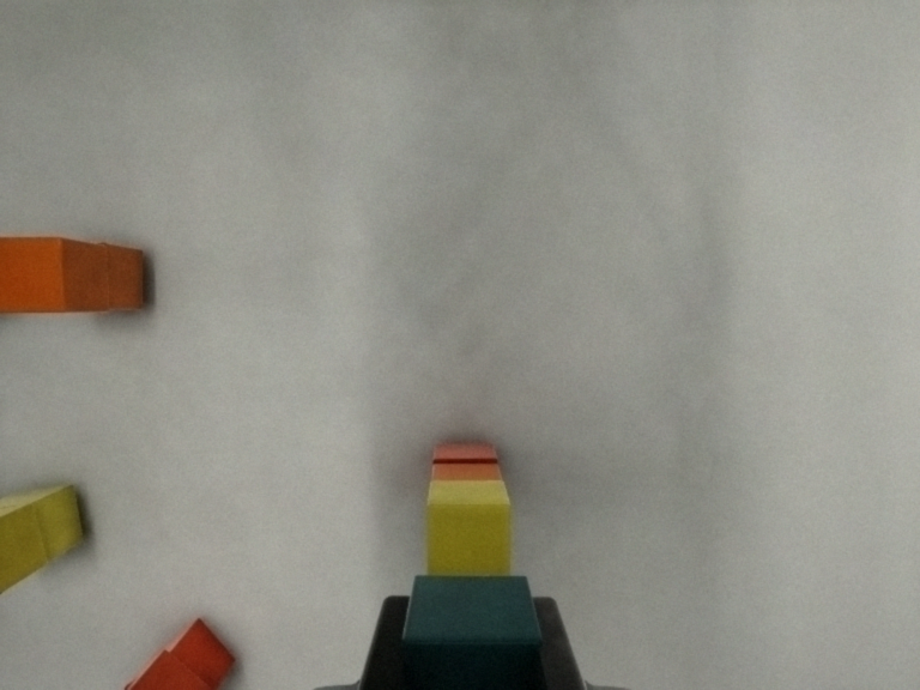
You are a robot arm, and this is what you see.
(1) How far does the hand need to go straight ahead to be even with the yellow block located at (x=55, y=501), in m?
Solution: 0.113m
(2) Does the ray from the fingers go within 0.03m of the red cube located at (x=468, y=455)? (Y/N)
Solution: Y
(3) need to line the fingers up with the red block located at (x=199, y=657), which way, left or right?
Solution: left
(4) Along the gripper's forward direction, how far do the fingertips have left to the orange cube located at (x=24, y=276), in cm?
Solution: 7.4cm
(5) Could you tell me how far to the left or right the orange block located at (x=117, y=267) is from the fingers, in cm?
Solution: left 13.8cm
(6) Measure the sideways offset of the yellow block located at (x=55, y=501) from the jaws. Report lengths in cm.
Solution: left 17.1cm
